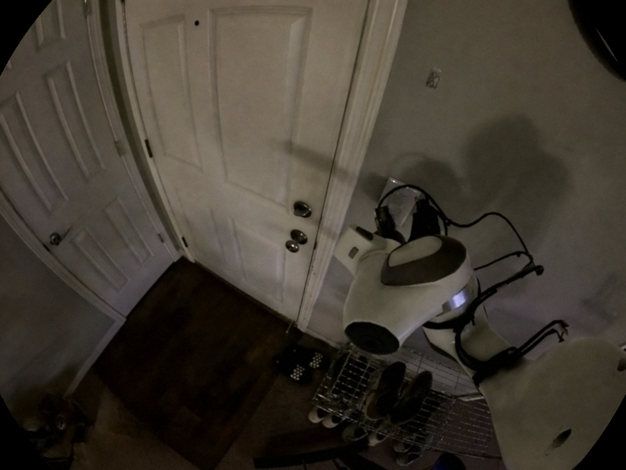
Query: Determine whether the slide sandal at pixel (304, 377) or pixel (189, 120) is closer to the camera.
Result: Pixel (189, 120) is closer.
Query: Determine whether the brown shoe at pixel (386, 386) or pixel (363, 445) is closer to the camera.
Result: The brown shoe at pixel (386, 386) is closer.
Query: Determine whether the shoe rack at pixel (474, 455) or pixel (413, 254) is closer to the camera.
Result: Pixel (413, 254) is closer.
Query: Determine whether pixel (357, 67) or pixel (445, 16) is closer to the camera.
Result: Pixel (445, 16) is closer.
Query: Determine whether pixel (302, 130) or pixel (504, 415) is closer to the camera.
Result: Pixel (504, 415) is closer.
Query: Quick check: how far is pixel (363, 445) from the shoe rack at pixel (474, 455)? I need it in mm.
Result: Straight line: 668 mm.
